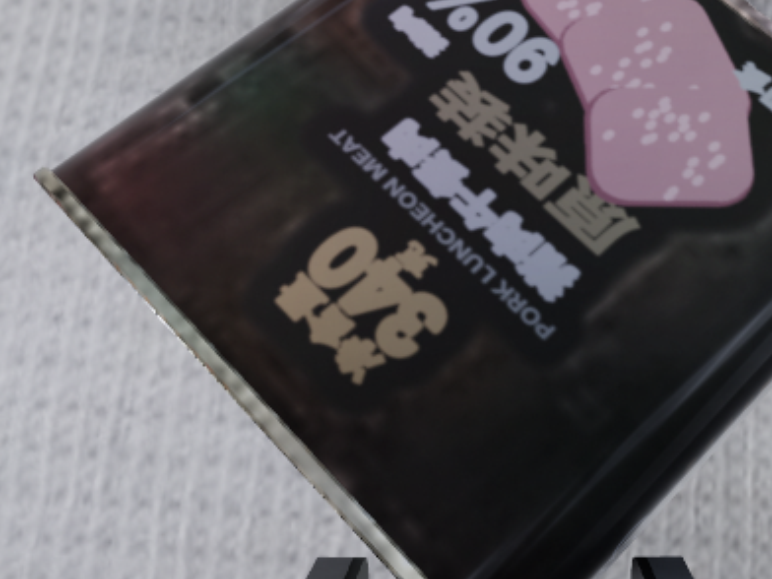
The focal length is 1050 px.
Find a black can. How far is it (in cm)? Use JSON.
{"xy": [505, 349], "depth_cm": 13.3}
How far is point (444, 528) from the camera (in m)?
0.124
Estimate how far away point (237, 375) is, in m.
0.130
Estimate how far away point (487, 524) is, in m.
0.124
